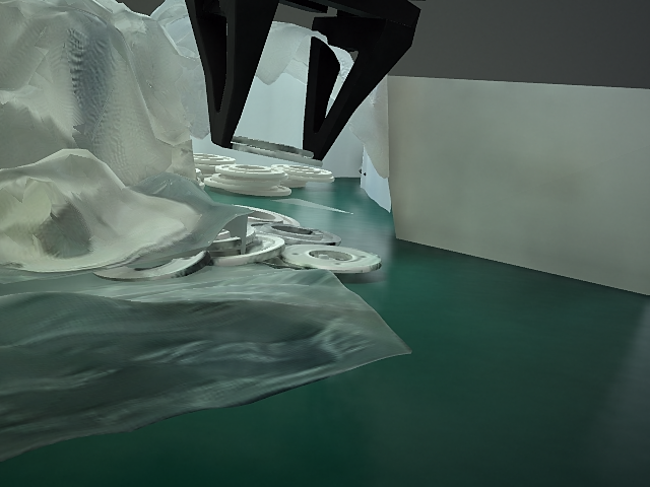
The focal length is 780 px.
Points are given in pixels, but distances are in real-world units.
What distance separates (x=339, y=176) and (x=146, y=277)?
1.410 ft

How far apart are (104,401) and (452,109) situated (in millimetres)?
301

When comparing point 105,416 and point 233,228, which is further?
point 233,228

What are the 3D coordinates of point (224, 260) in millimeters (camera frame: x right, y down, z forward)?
(-40, 7, 311)

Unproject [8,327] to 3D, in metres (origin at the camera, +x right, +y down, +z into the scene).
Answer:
(-0.067, 0.018, 0.164)

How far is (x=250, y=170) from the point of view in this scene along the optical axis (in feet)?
1.765

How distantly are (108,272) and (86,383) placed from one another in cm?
14.7

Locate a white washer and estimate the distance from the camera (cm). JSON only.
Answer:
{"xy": [242, 181], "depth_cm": 53.4}

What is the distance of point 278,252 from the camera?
326 mm

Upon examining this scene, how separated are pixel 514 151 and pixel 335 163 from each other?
1.044 feet

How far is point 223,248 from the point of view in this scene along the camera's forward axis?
1.033 ft

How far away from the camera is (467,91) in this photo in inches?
15.50

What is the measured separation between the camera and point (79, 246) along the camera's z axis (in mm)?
283

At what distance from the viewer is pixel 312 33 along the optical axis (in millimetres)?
397

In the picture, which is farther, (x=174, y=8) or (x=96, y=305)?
(x=174, y=8)

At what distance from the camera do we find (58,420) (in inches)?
4.93

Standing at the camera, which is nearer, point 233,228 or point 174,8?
point 233,228

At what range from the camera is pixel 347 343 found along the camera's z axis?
169 millimetres
